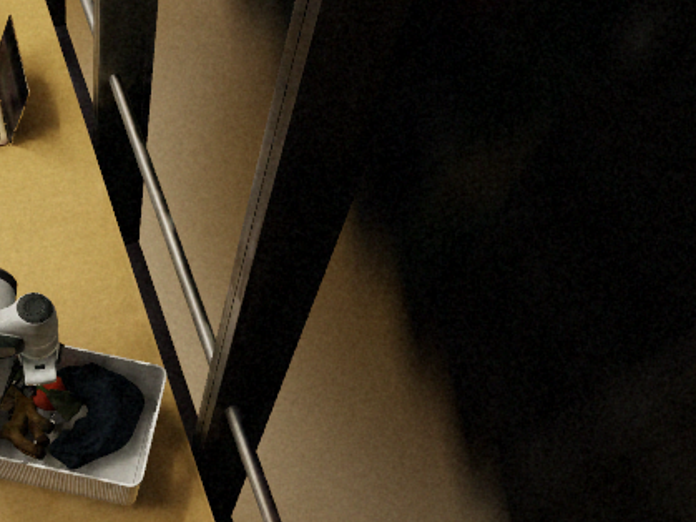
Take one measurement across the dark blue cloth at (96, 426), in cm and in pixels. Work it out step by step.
Real size ≈ 20.9 cm
Opposite edges: (94, 460), (102, 367)
Size in pixels = √((102 - 94)² + (460 - 367)²) = 93 px
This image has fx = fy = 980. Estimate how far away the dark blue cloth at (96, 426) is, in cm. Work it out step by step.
Distance from the camera = focal length × real size / size in pixels = 980 × 20.9 / 93 = 220.2 cm
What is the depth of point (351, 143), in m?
1.45
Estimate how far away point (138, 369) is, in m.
2.27
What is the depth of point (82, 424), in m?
2.20
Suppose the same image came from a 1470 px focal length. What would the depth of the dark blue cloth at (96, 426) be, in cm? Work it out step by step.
Distance from the camera = focal length × real size / size in pixels = 1470 × 20.9 / 93 = 330.4 cm
